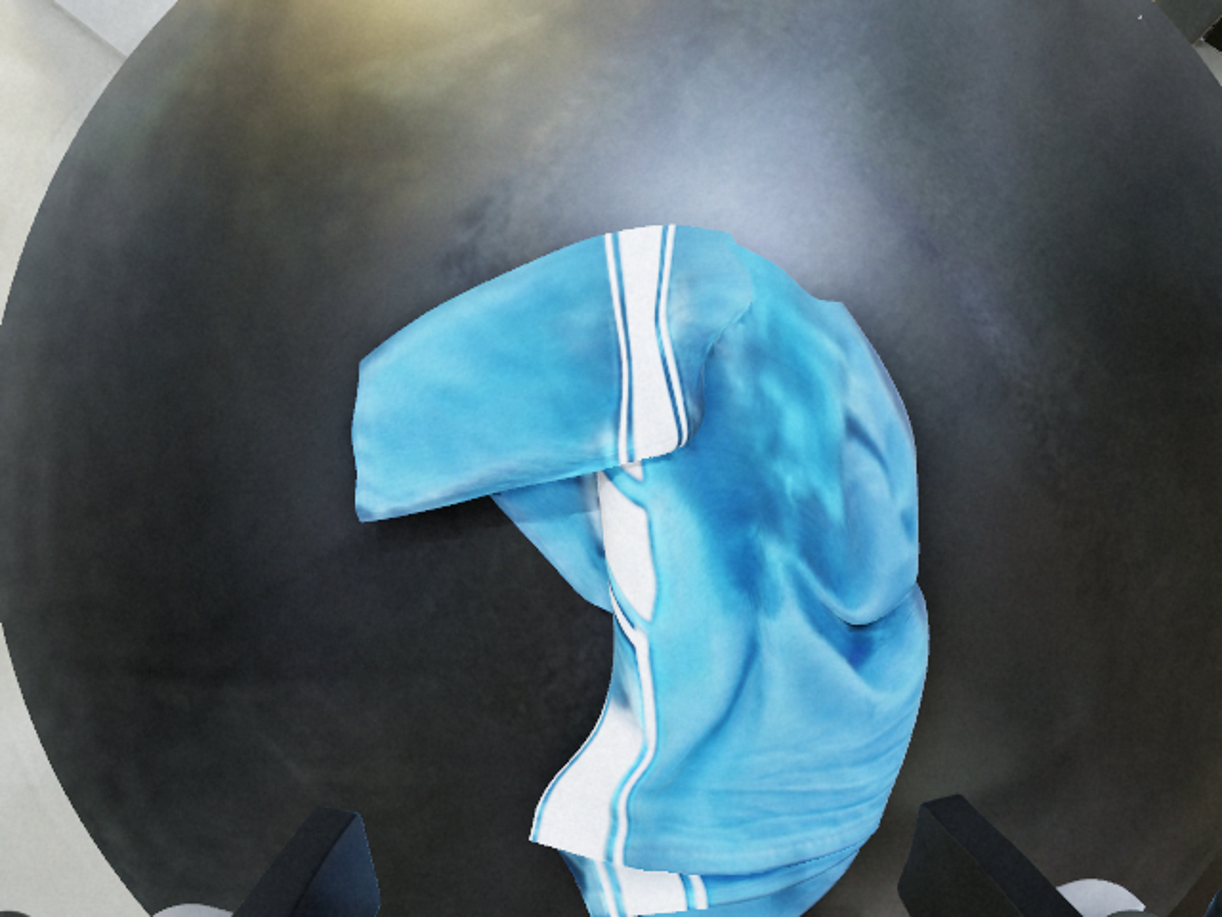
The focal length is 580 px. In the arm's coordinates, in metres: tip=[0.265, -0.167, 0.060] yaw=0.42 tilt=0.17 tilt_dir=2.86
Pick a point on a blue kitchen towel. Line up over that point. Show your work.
Blue kitchen towel: at (585, 377)
Going straight down, the gripper lands at: (668, 682)
Error right in the picture: about -0.031 m
Error up in the picture: about 0.104 m
Picture right, in the arm's axes = (cos(yaw), sin(yaw)) = (cos(0.42), sin(0.42)) = (0.913, 0.408)
Picture up, in the arm's axes = (-sin(yaw), cos(yaw)) = (-0.408, 0.913)
Move = error right * picture right + error up * picture up = -0.031 * (0.913, 0.408) + 0.104 * (-0.408, 0.913) = (-0.071, 0.082) m
Goal = tip + move = (0.265, -0.167) + (-0.071, 0.082) = (0.194, -0.085) m
Length of the move = sqrt((-0.071)^2 + 0.082^2) = 0.108 m
Lined up before moving (within 0.02 m)? 0.108 >= 0.02, so no
